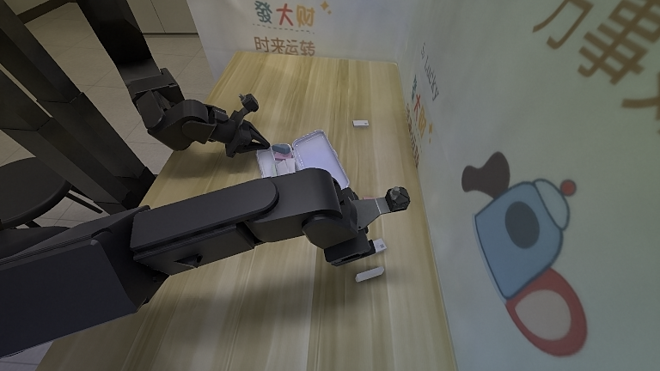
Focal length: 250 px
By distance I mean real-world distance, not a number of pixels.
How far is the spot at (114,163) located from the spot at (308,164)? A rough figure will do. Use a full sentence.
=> The distance of the spot at (114,163) from the spot at (308,164) is about 58 cm.
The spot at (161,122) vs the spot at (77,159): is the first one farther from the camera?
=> no
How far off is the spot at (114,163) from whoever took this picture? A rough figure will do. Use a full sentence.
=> The spot at (114,163) has a depth from the camera of 71 cm.
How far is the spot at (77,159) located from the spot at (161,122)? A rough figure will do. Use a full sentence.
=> The direct distance between the spot at (77,159) and the spot at (161,122) works out to 28 cm.
